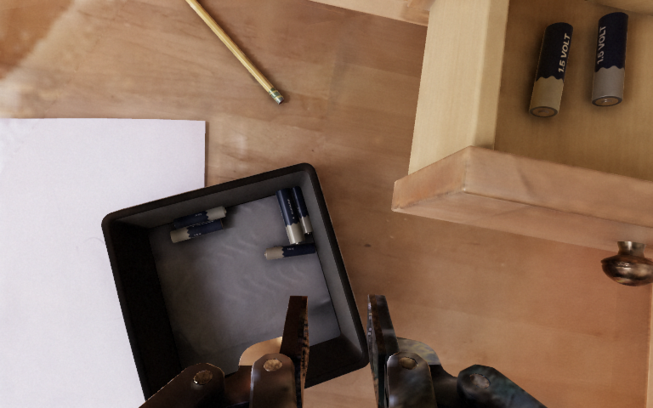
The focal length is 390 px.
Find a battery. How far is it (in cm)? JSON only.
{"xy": [606, 43], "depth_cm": 21.5}
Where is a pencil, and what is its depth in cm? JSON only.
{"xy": [226, 41], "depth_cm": 36.7}
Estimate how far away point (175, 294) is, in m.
0.34
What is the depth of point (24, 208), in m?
0.34
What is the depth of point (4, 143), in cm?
33.9
